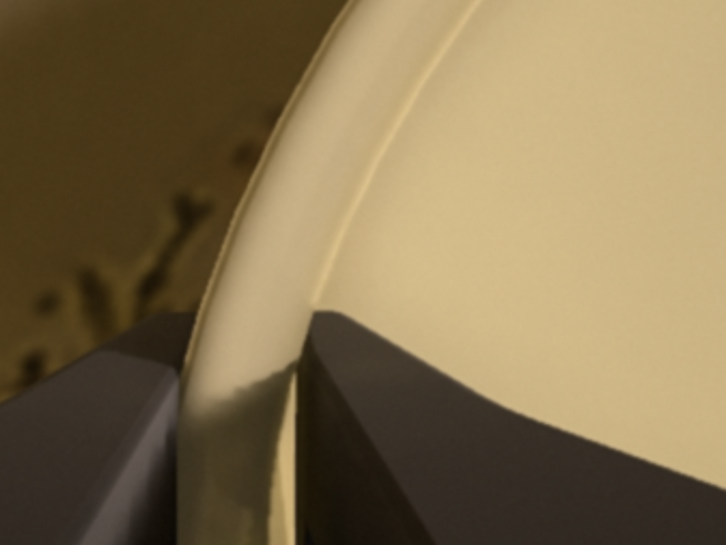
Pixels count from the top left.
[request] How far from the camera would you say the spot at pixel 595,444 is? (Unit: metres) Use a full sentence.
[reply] Measured from the camera, the spot at pixel 595,444 is 0.065 m away.
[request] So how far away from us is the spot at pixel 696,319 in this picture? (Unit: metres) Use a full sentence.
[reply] Relative to the camera, the spot at pixel 696,319 sits at a depth of 0.139 m.
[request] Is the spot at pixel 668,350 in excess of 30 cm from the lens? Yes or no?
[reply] no
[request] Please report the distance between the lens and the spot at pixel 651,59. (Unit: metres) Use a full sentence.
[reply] Looking through the camera, the spot at pixel 651,59 is about 0.128 m away.
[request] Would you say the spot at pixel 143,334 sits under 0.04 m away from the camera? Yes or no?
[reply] no
